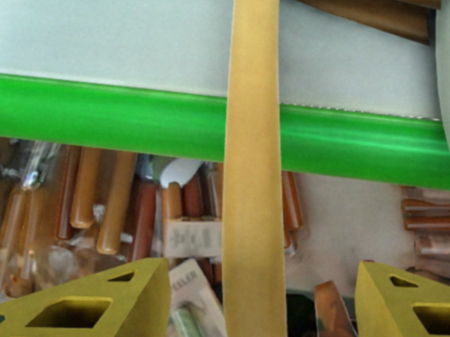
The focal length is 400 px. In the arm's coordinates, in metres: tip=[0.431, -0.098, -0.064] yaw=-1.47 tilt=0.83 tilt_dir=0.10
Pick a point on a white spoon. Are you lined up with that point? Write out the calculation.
White spoon: pixel (178, 168)
Where the gripper would land, going straight down: (262, 274)
Gap right in the picture ~ -0.100 m
Gap up in the picture ~ 0.124 m
Picture right, in the arm's axes = (cos(yaw), sin(yaw)) = (cos(-1.47), sin(-1.47)) = (0.101, -0.995)
Picture up, in the arm's axes = (-sin(yaw), cos(yaw)) = (0.995, 0.101)
Move = gap right * picture right + gap up * picture up = -0.100 * (0.101, -0.995) + 0.124 * (0.995, 0.101) = (0.113, 0.112) m
Goal = tip + move = (0.431, -0.098) + (0.113, 0.112) = (0.544, 0.014) m
Length of the move = sqrt(0.113**2 + 0.112**2) = 0.159 m
Lined up (within 0.02 m)? 0.159 >= 0.02, so no
